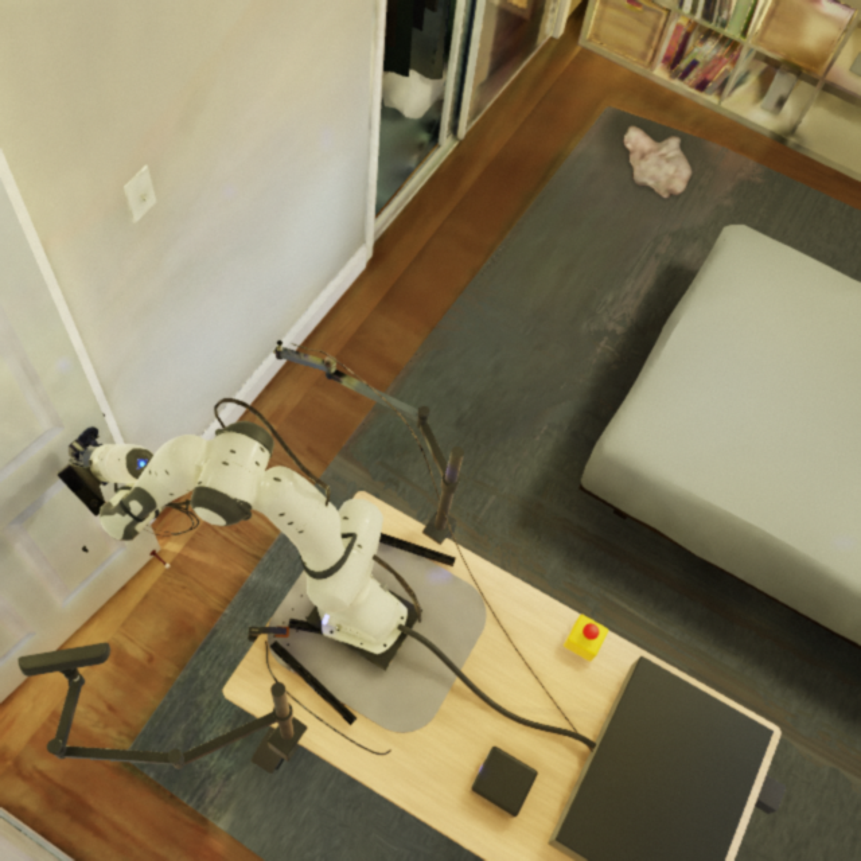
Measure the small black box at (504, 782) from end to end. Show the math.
Actual size ≈ 12.1 cm
Edges: (480, 768), (527, 796)
Size in the image = √((527 - 480)² + (796 - 768)²) = 55 px
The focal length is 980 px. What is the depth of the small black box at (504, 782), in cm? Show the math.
Depth = focal length · actual size / size in the image = 980 · 12.1 / 55 = 215.6 cm
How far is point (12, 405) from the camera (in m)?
2.119
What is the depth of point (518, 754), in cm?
231.9
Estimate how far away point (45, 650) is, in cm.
301.3
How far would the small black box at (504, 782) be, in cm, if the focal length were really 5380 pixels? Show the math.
Depth = focal length · actual size / size in the image = 5380 · 12.1 / 55 = 1183.6 cm
